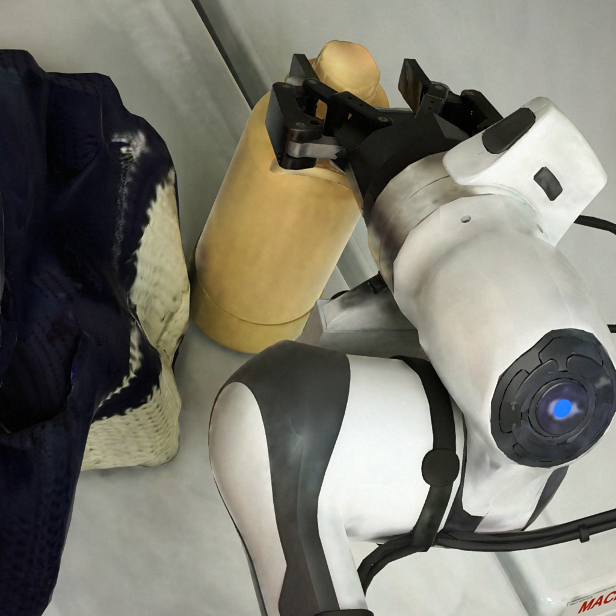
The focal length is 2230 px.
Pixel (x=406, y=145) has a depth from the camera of 122 cm.
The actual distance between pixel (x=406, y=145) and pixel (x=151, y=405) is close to 28 cm.
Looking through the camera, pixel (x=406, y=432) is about 111 cm away.
